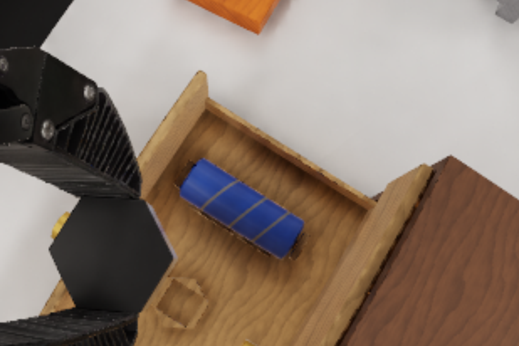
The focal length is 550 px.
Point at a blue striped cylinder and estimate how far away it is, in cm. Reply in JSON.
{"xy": [259, 217], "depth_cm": 27.1}
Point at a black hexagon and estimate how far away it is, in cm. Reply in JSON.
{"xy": [130, 274], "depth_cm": 17.5}
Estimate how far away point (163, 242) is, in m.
0.180
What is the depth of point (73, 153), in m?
0.141
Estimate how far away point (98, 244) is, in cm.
17.5
